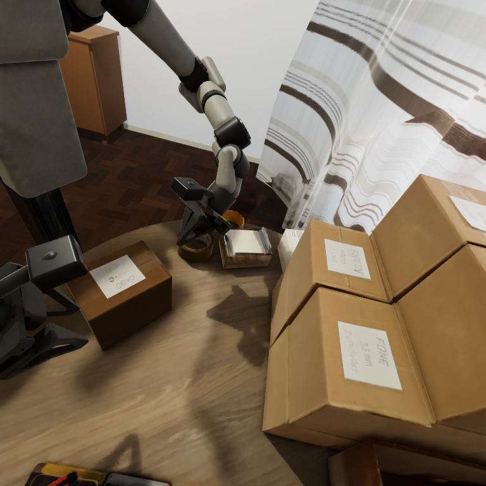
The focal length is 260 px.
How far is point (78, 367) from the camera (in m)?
0.457
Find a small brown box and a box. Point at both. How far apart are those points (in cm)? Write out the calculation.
Small brown box: at (123, 288), depth ≈ 43.8 cm
Box: at (274, 404), depth ≈ 42.1 cm
Gap across the image ≈ 31.9 cm
Depth gap = 43.8 − 42.1 = 1.7 cm
Straight-line distance = √(gap across the image² + depth gap²) = √(31.9² + 1.7²) = 31.9 cm
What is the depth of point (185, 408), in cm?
44.9
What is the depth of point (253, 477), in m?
0.405
